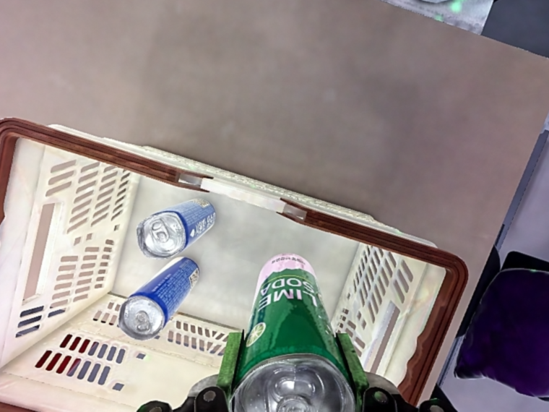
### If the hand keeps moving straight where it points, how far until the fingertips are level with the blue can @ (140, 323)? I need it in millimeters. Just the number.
127

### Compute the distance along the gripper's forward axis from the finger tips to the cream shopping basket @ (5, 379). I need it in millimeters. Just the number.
84

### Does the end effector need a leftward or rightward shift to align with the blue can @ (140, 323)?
left

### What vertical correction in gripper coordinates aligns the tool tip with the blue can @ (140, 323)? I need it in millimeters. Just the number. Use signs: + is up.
-66

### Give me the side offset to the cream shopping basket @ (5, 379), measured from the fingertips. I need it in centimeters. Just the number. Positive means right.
-26.6

